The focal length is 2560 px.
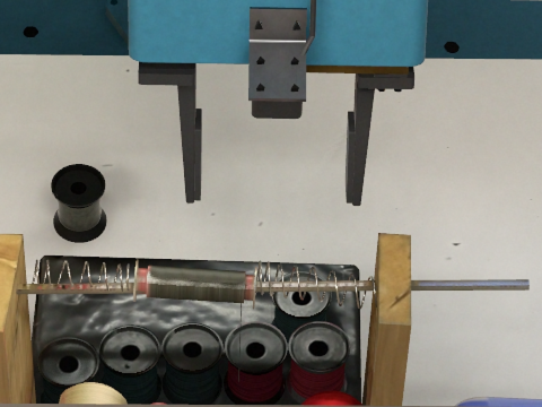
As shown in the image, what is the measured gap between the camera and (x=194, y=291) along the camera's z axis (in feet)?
3.921

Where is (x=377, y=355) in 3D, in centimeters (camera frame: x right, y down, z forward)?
(5.0, 7.1, 119.0)

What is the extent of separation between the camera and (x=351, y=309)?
1.359 meters

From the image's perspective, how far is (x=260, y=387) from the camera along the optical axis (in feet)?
4.283

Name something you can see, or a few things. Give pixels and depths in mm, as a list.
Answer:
- black spool [70,218]: 1470 mm

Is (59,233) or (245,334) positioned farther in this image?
(59,233)

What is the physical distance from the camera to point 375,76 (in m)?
1.233

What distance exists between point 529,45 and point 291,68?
1015 millimetres

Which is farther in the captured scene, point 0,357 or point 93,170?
point 93,170

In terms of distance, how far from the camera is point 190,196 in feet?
4.177

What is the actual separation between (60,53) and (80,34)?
28 millimetres

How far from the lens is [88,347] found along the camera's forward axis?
1300 mm

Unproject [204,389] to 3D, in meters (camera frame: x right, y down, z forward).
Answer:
(-0.034, 0.095, 1.309)

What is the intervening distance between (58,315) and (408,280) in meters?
0.242

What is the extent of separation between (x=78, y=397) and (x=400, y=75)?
0.225 meters

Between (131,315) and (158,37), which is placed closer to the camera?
(158,37)

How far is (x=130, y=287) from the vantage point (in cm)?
119.8

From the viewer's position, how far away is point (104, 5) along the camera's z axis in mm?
2211
